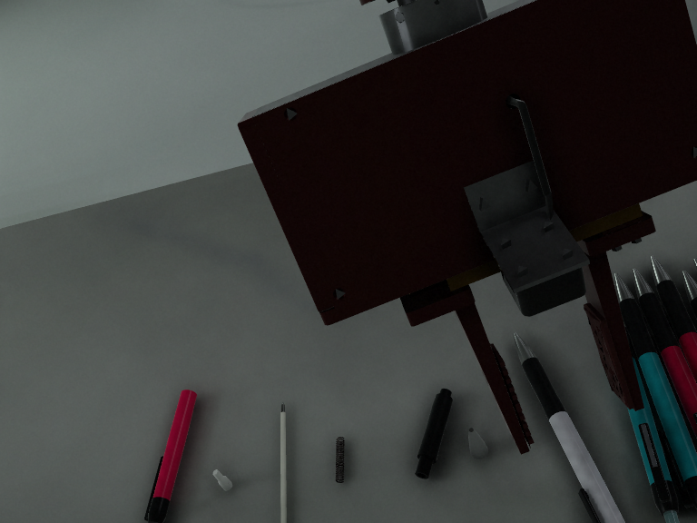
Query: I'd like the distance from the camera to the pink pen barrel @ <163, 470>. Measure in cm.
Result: Approx. 43cm.
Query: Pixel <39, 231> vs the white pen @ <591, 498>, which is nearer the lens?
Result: The white pen @ <591, 498>.
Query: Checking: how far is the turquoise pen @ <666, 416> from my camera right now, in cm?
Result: Approx. 36cm.
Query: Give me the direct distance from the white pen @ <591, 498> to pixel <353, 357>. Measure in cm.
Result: Approx. 15cm.
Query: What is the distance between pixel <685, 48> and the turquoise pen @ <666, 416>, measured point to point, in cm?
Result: Approx. 17cm.
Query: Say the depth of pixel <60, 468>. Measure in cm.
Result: Approx. 46cm.
